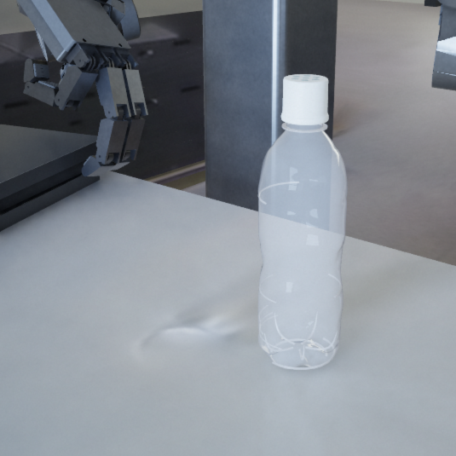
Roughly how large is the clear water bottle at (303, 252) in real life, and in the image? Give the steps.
True size ~ 17.9 cm
Endpoints: (303, 125), (303, 369)
Size in the image = 369 - 125 = 244 px
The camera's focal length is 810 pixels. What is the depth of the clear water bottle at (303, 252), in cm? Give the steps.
Distance = focal length * true size / size in the image = 810 * 17.9 / 244 = 59.4 cm
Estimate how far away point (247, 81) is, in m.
1.065
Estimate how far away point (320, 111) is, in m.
0.541
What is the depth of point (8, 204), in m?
0.863
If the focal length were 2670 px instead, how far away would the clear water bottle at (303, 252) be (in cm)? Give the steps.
Distance = focal length * true size / size in the image = 2670 * 17.9 / 244 = 195.9 cm
